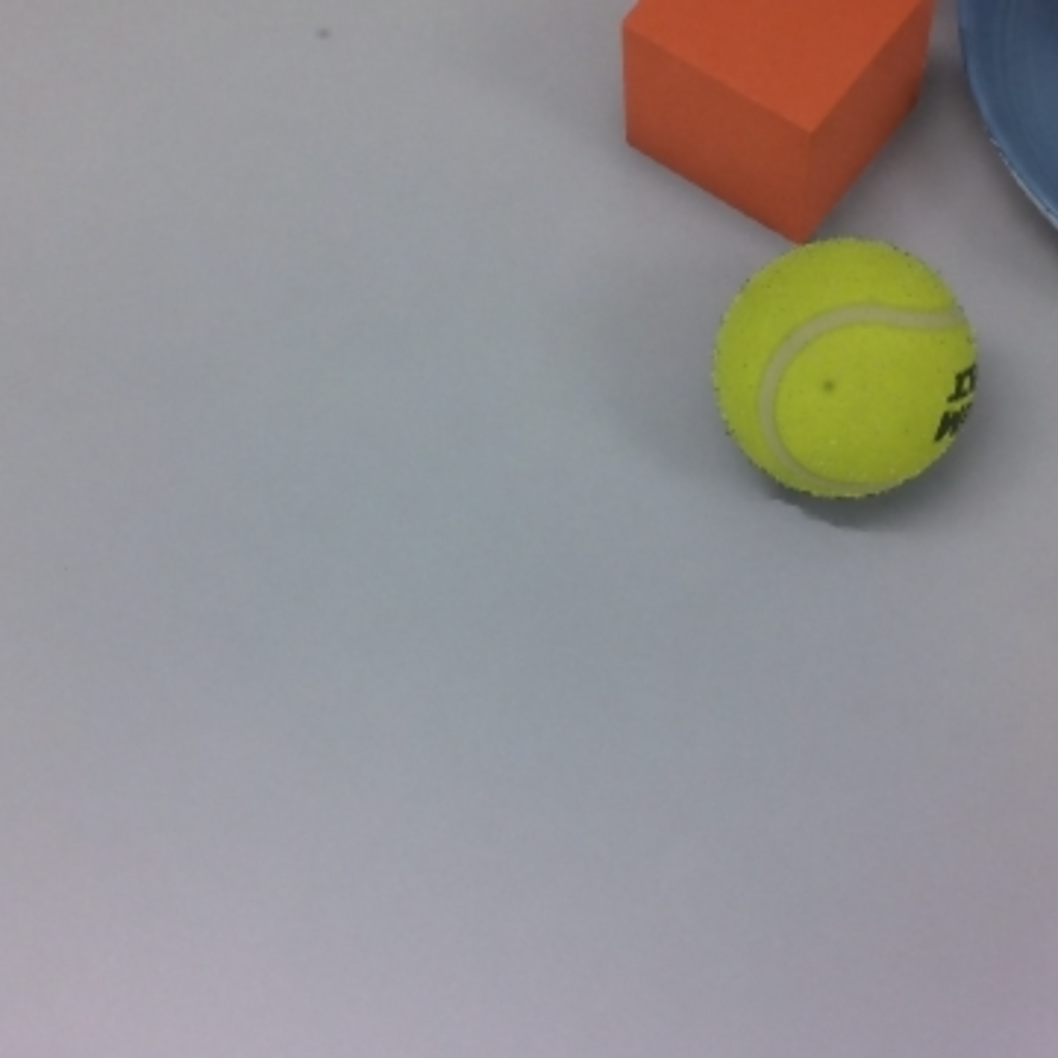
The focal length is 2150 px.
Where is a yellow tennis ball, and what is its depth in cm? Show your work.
Location: (818, 348)
Endpoints: (726, 421), (963, 313)
Size in pixels = √((963 − 726)² + (421 − 313)²) = 260 px
Physical size ≈ 6.5 cm
Depth = focal length × physical size / size in pixels = 2150 × 6.5 / 260 = 53.8 cm
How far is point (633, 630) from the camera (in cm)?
57.5
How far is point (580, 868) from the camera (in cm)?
55.2
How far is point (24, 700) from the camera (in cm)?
58.7
